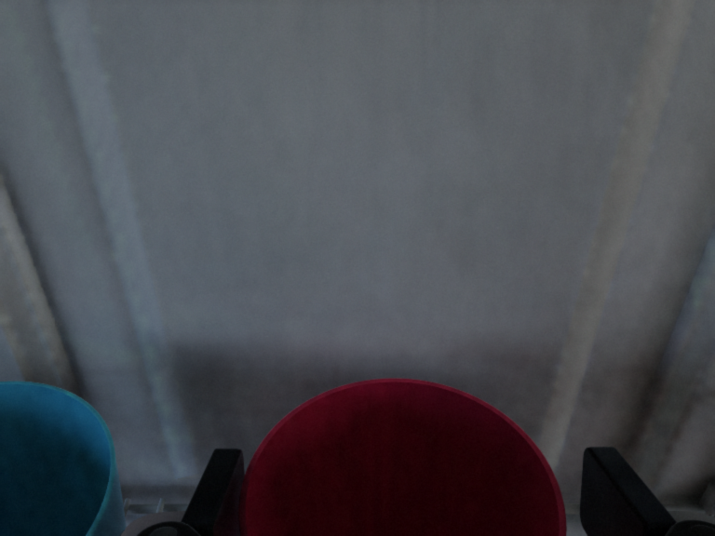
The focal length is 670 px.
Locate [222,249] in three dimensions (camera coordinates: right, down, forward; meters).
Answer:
(-0.038, -0.005, 0.190)

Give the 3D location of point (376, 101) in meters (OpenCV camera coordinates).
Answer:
(0.005, -0.040, 0.163)

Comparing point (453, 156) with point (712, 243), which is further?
point (712, 243)

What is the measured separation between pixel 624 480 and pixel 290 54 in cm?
12.2

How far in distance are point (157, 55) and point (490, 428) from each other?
0.13 metres

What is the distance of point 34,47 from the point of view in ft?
0.52

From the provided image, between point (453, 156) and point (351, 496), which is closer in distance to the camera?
point (453, 156)

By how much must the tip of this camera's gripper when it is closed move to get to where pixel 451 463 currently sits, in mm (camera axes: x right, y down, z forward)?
(13, 6, 17)

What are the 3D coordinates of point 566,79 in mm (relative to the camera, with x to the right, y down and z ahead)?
(50, -45, 160)

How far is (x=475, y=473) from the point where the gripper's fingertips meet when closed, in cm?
2.4

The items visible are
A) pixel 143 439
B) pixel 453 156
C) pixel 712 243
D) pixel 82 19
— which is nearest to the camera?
pixel 82 19

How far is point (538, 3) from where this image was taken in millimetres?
149

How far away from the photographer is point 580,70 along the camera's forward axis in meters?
0.16

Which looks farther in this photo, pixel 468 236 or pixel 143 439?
pixel 143 439

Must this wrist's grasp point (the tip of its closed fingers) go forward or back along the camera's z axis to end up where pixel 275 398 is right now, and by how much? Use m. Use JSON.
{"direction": "forward", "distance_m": 0.045}

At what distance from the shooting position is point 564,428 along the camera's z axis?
24.6 cm

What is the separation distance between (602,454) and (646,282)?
0.07 meters

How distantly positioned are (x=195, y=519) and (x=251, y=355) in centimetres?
8.5

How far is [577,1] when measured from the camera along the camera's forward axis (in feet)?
0.49

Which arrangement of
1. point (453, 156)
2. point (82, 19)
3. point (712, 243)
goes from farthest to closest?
point (712, 243), point (453, 156), point (82, 19)

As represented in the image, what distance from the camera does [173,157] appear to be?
172 mm

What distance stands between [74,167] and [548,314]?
0.14 m

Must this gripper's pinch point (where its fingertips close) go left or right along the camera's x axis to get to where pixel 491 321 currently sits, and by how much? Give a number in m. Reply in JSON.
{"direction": "right", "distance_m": 0.027}

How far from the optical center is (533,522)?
0.17 m

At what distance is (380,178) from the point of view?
0.576 ft

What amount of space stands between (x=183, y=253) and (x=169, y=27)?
0.209 feet

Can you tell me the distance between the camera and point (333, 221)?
184 mm
